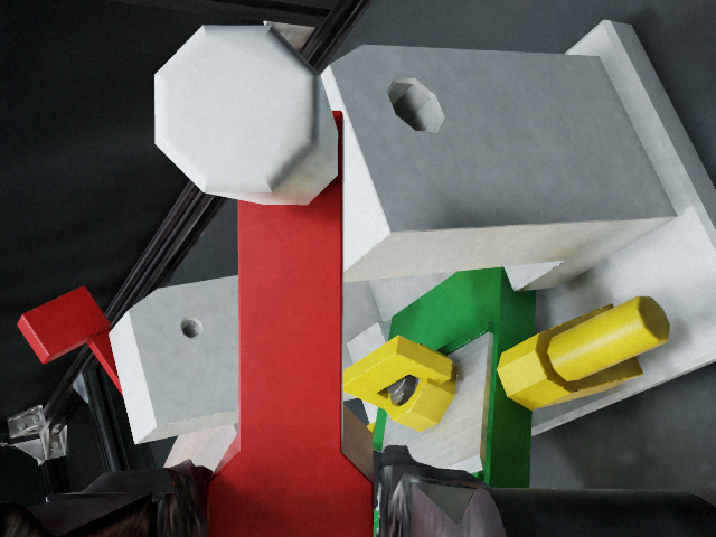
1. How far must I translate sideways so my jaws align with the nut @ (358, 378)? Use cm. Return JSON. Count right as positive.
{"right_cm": 1.0}
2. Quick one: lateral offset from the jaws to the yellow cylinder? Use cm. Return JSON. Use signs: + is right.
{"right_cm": 8.6}
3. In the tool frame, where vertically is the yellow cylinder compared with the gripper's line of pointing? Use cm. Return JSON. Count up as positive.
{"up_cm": 1.5}
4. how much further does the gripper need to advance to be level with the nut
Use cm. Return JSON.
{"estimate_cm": 13.5}
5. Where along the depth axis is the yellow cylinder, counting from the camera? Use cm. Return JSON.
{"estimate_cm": 22.4}
